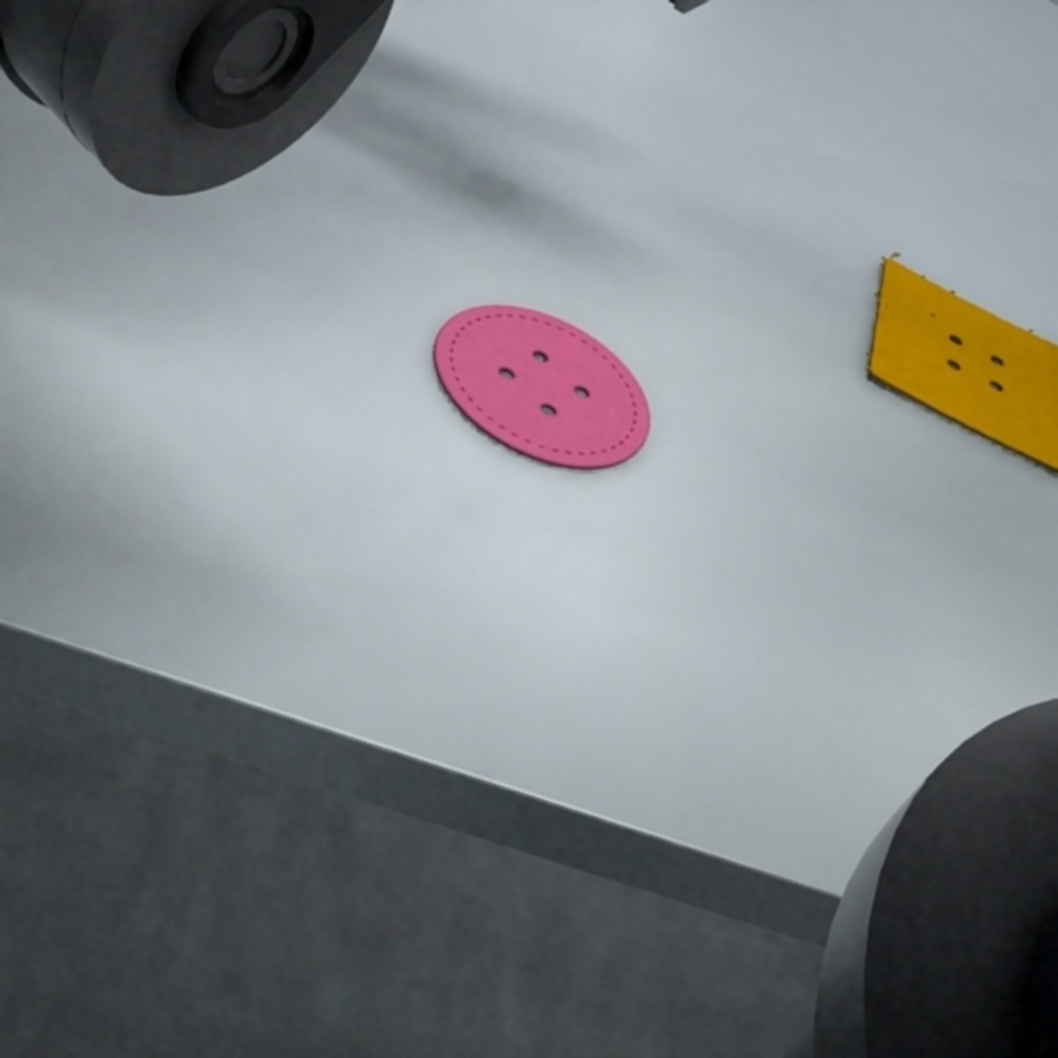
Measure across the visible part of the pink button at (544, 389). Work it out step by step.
Real span ~ 8.1 cm
Edges: (436, 335), (645, 439)
Apparent span = sqrt((645 - 436)**2 + (439 - 335)**2) = 233 px
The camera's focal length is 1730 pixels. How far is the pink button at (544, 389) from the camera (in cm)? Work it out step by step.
Distance = focal length * real span / apparent span = 1730 * 8.1 / 233 = 60.1 cm
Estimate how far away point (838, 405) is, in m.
0.673
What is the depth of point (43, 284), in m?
0.544
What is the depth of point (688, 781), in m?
0.503
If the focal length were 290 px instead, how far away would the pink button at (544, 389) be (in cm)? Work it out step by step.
Distance = focal length * real span / apparent span = 290 * 8.1 / 233 = 10.1 cm
